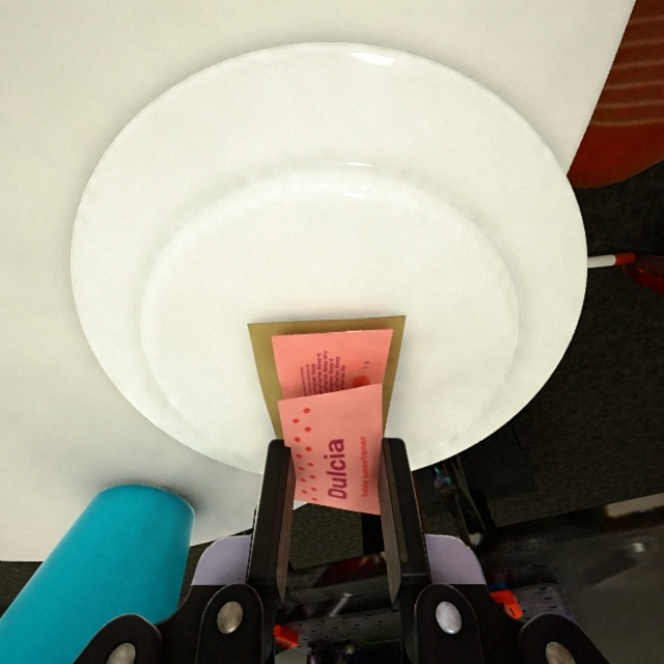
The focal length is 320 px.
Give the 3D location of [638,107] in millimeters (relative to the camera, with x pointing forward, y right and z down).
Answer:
(292, 283, -207)

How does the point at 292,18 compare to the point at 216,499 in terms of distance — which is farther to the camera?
the point at 216,499

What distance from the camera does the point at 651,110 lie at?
29.4 centimetres

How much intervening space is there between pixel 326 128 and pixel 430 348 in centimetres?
7.3

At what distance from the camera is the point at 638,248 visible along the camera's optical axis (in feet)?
2.758

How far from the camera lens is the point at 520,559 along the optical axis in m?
0.251

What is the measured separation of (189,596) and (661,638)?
1.995ft

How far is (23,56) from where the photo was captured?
0.248 ft

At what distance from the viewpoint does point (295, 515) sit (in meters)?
1.701

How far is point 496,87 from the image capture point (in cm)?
7.9

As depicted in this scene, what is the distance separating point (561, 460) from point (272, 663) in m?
1.760

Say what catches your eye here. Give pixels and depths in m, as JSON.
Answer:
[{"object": "pink packet", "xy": [319, 427], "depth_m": 0.091}, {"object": "white plate", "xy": [189, 233], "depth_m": 0.088}]

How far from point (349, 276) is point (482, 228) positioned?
1.63 inches

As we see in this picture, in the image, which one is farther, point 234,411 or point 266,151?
point 234,411

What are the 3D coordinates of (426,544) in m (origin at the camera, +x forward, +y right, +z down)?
(0.077, 0.023, 0.051)

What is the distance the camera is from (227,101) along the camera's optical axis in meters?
0.078

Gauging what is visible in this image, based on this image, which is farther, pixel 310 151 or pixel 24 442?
pixel 24 442

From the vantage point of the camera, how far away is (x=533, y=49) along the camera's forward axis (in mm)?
75
